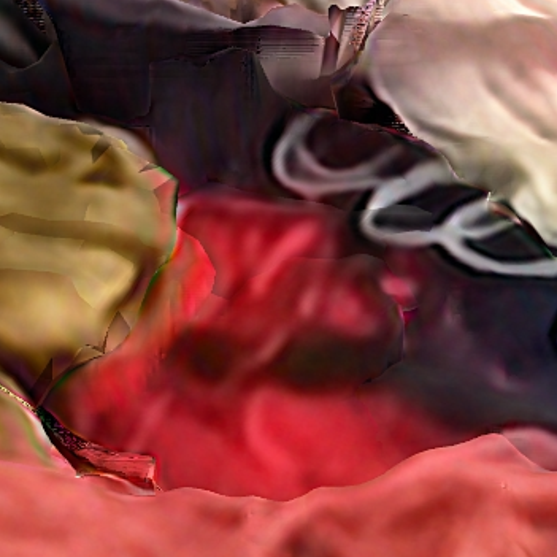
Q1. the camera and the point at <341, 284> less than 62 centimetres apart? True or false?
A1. true

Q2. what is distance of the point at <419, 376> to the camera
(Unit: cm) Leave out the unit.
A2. 23.0

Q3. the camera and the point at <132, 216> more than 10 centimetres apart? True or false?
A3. true

